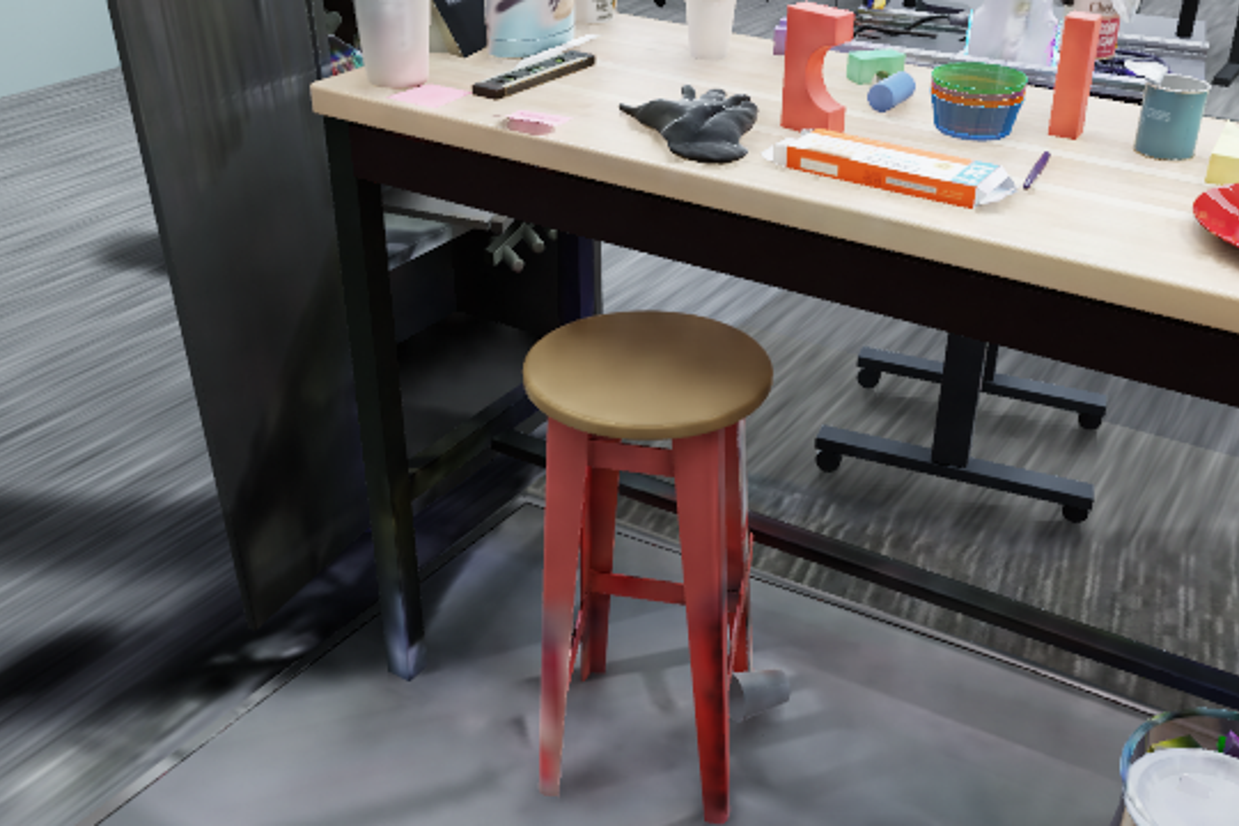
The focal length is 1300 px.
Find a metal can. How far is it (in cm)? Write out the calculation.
Position in the image: (1173, 143)
Edges: (1147, 158), (1168, 73)
Size in pixels = √((1168 − 1147)² + (158 − 73)²) = 88 px
True size ≈ 11.3 cm
Depth = focal length × true size / size in pixels = 1300 × 11.3 / 88 = 166.9 cm
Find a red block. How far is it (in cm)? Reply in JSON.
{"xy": [813, 95], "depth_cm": 159.8}
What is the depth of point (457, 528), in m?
2.608
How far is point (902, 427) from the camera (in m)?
3.004
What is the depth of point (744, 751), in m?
2.093
